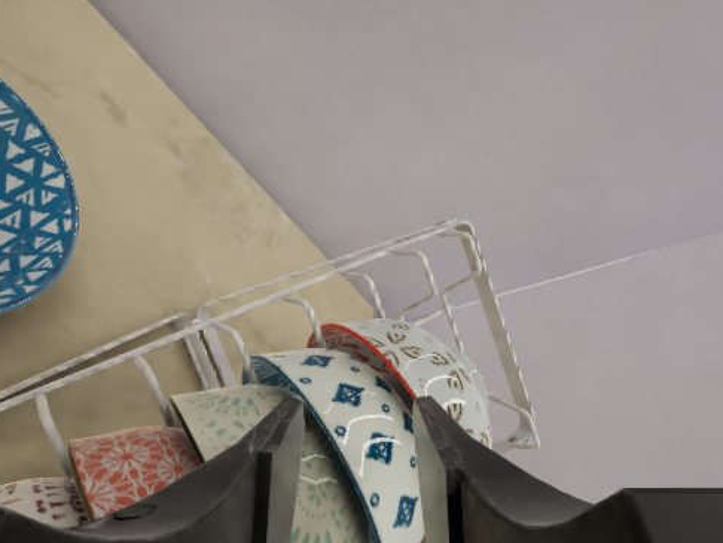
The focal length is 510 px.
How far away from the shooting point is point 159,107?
16.61 inches

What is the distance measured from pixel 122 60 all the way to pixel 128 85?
20 mm

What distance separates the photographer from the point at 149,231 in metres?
0.371

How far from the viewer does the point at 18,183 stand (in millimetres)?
253

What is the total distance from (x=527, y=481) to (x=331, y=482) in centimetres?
11.9

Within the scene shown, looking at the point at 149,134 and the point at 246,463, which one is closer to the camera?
the point at 246,463

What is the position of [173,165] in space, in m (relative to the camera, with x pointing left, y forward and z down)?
(0.145, 0.415, -0.082)

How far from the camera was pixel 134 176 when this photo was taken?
0.374 meters

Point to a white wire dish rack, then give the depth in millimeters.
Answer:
(192, 342), 363 millimeters

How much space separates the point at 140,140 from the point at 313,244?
0.238m

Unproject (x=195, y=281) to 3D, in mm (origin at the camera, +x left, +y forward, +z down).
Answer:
(124, 397, 9)

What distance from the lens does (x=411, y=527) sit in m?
0.194

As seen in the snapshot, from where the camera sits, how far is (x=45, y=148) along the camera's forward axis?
25.0cm

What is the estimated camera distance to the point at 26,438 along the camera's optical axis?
0.842 feet

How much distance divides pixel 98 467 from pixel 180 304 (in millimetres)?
212

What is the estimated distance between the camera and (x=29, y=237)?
0.810 feet

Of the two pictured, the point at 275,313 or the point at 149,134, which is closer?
the point at 149,134

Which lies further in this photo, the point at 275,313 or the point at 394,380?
the point at 275,313
